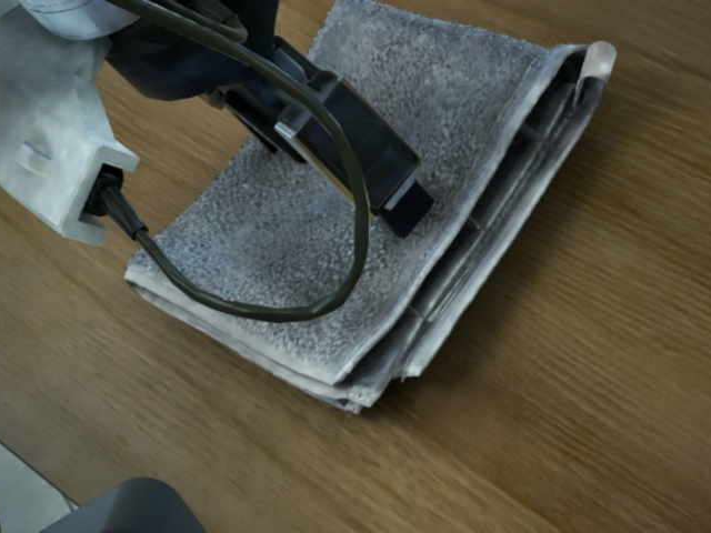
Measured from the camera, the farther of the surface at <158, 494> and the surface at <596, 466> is the surface at <596, 466>.
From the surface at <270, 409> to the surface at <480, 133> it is 145 mm.
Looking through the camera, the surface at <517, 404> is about 1015 mm away.
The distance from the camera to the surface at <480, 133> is 1070 mm.
